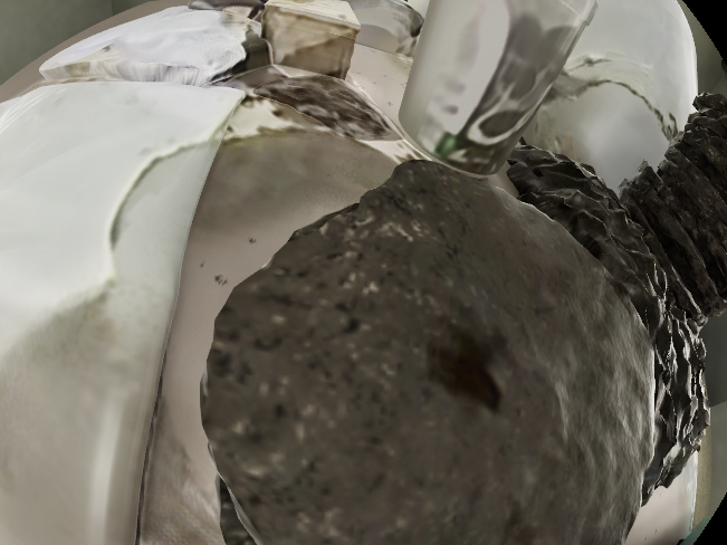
Point [563, 443] closer than 7 in to the lens? Format: JSON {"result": true}
Guess how far the translucent container @ [499, 69] is from the lens. I need it in inches. Format: JSON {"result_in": 6.3}
Could you estimate how far the block @ [309, 20] is from the camera? I need it in inches. Format: JSON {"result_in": 9.1}
